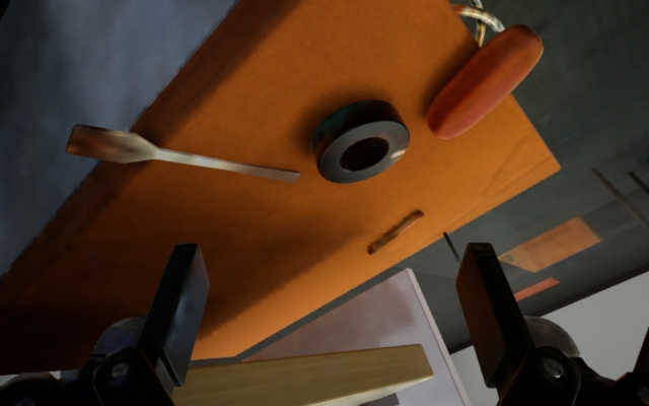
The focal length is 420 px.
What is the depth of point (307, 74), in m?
0.231
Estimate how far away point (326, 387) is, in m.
0.248
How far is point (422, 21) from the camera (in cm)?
22.4
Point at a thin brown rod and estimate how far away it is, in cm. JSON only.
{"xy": [409, 222], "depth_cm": 43.9}
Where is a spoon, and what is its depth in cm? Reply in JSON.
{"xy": [131, 147], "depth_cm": 23.2}
